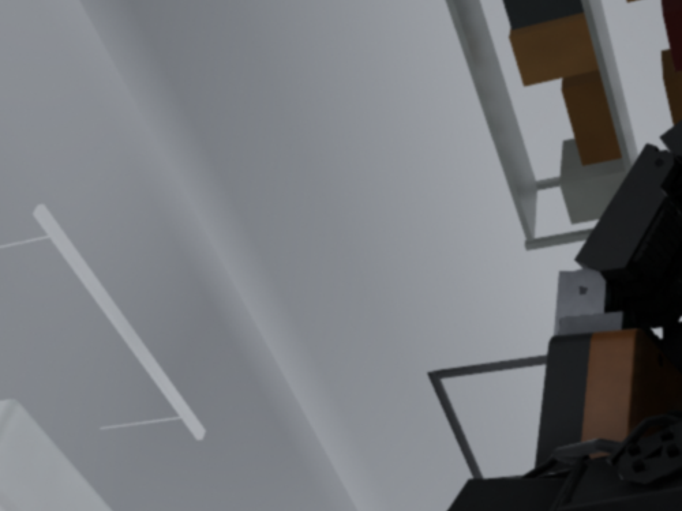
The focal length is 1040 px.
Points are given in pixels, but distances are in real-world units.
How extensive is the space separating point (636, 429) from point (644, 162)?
133mm

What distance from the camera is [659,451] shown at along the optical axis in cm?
28.5

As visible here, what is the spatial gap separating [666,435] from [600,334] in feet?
0.274

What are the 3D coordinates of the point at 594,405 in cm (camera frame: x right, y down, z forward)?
(8.6, 5.1, 35.3)

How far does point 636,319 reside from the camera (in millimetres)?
401

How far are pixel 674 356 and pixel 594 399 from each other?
0.257ft

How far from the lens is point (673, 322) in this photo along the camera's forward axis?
1.359ft

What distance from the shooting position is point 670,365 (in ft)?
1.248

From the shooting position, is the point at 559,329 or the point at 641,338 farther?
the point at 559,329

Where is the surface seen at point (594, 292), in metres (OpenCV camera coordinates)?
(0.093, 0.014, 0.382)

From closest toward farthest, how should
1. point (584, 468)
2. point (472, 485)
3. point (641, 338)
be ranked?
point (584, 468) < point (472, 485) < point (641, 338)

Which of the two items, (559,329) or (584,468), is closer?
(584,468)

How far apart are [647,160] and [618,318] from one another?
65 millimetres

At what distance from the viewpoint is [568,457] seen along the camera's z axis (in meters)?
0.319

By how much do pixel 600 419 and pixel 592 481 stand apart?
56 millimetres

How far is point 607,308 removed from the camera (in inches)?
14.94

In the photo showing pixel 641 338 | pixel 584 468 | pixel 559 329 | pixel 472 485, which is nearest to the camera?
pixel 584 468

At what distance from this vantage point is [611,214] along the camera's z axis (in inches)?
15.44

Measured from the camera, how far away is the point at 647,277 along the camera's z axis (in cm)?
39.1

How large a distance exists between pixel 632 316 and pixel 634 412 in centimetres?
6.3

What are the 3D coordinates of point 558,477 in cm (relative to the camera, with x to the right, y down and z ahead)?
(6.8, 7.0, 32.6)

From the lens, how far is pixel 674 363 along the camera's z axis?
41.4 centimetres
